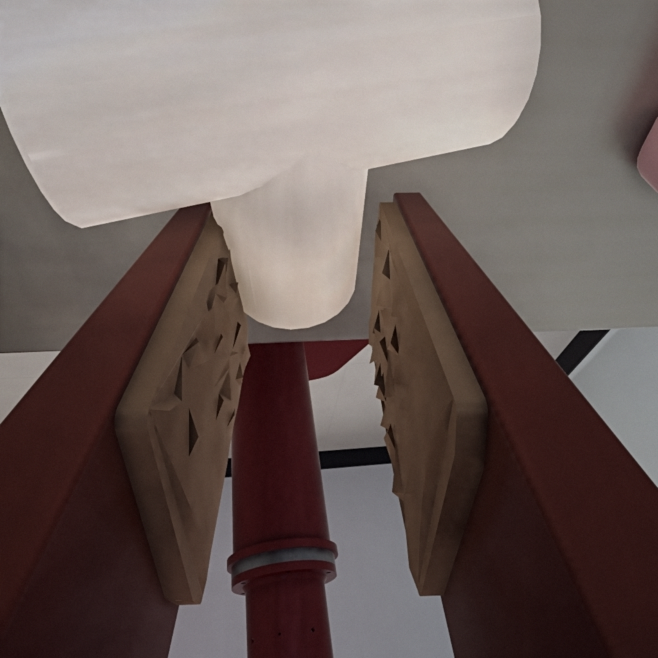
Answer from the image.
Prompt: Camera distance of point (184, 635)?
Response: 1566 mm

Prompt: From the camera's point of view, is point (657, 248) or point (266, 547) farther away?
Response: point (266, 547)

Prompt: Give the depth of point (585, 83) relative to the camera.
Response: 108 mm

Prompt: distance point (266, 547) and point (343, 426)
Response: 1324 mm

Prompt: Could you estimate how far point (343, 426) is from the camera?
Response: 1884 mm

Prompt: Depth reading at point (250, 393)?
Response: 720 mm

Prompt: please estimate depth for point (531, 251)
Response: 149 mm

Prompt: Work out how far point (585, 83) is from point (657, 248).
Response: 75 mm

